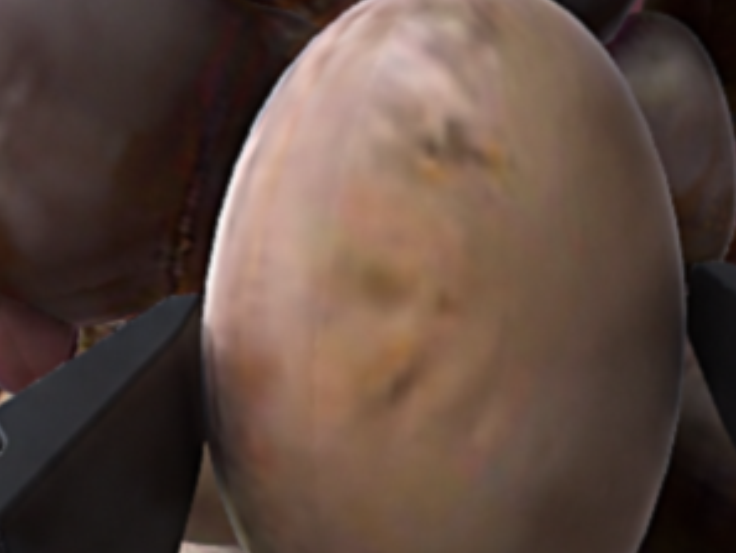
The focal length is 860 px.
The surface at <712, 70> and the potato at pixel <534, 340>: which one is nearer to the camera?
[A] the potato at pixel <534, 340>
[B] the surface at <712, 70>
A
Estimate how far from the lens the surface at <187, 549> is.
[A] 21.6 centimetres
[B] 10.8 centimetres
A
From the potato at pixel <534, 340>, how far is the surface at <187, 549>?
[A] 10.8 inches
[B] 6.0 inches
B
